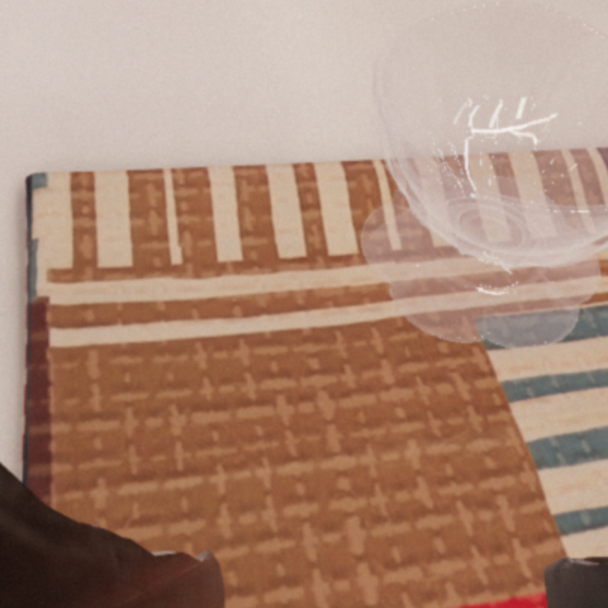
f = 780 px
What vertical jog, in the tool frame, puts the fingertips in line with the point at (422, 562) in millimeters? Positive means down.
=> 95
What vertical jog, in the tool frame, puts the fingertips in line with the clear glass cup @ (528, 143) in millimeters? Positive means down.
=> -10
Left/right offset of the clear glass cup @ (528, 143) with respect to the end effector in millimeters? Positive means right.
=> 71
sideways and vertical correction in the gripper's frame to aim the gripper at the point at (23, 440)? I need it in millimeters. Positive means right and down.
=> [-105, 65]
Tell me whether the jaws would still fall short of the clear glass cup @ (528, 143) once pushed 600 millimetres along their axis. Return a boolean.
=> False
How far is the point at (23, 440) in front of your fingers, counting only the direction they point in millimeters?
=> 131
